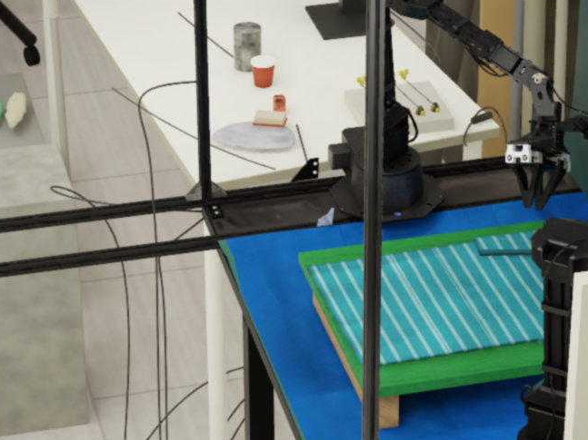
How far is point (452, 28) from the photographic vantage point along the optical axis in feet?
13.279

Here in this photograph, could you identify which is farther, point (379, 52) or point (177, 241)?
point (177, 241)

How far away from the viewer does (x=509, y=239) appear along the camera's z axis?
404.9cm

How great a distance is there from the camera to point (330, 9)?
5.165m

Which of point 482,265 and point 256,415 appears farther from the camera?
point 256,415

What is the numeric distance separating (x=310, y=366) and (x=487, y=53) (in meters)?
0.636

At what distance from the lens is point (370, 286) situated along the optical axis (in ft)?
10.212

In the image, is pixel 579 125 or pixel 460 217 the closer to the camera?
pixel 579 125

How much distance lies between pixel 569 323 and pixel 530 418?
0.683 feet

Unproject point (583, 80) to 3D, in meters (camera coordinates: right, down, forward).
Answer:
(0.551, -0.266, 4.388)

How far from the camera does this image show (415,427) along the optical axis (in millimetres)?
3736

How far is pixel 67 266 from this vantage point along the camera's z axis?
4173 mm

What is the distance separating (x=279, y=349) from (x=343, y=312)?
153mm

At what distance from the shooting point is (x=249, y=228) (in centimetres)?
430.1

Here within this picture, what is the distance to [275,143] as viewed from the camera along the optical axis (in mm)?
4603

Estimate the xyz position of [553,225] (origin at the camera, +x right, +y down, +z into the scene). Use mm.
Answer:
(375, 8, 3344)

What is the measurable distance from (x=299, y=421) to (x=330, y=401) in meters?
0.076
